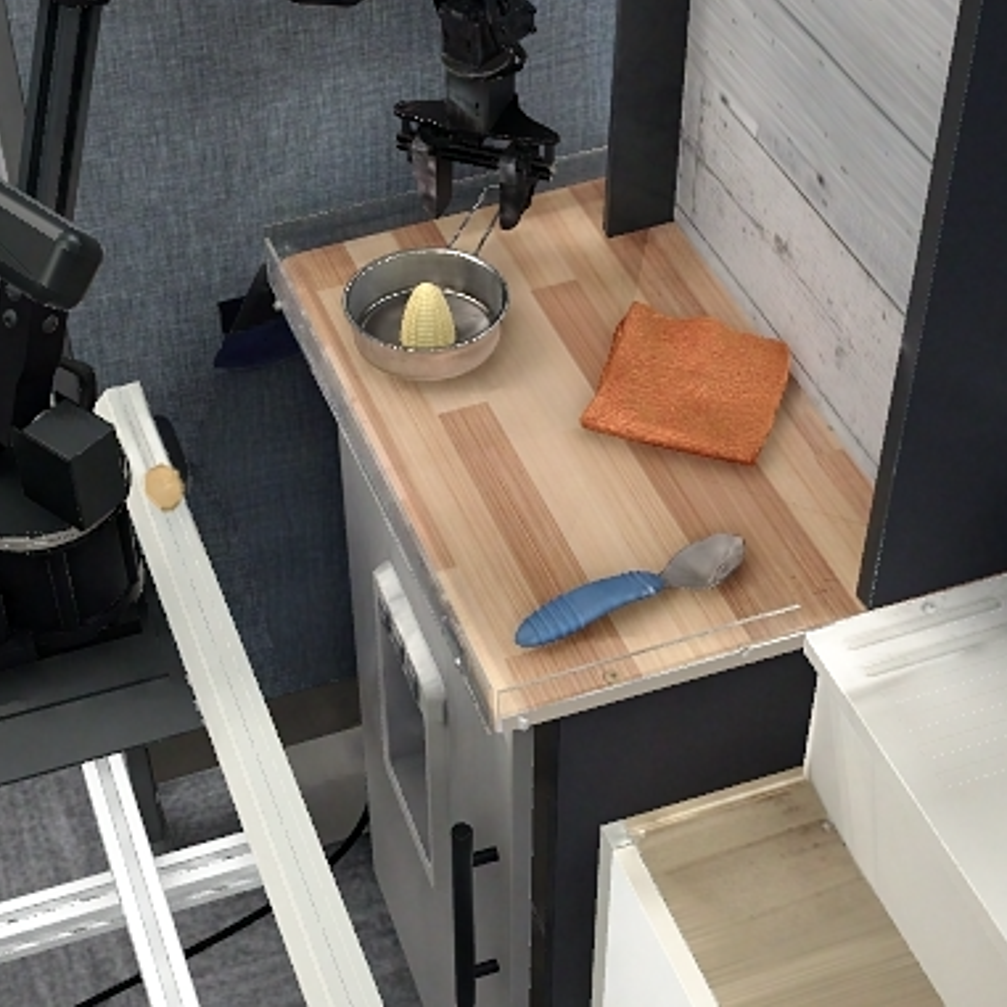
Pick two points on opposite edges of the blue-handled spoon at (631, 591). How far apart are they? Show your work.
Actual size ≈ 13.1 cm
Endpoints: (515, 637), (744, 548)
Apparent size = √((744 − 515)² + (637 − 548)²) = 246 px
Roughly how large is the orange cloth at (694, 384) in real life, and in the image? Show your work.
Actual size ≈ 9.9 cm
Endpoints: (605, 362), (779, 405)
Apparent size = √((779 − 605)² + (405 − 362)²) = 179 px
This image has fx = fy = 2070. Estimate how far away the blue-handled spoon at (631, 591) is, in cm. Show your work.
Depth = focal length × actual size ÷ apparent size = 2070 × 13.1 ÷ 246 = 110.2 cm
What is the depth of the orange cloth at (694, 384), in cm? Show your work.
Depth = focal length × actual size ÷ apparent size = 2070 × 9.9 ÷ 179 = 114.5 cm
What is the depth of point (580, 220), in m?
1.28
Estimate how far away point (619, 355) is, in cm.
116.6
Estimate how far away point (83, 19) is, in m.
0.90
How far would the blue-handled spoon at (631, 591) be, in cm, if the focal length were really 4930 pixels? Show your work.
Depth = focal length × actual size ÷ apparent size = 4930 × 13.1 ÷ 246 = 262.5 cm
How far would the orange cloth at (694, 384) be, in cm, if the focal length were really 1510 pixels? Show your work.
Depth = focal length × actual size ÷ apparent size = 1510 × 9.9 ÷ 179 = 83.5 cm
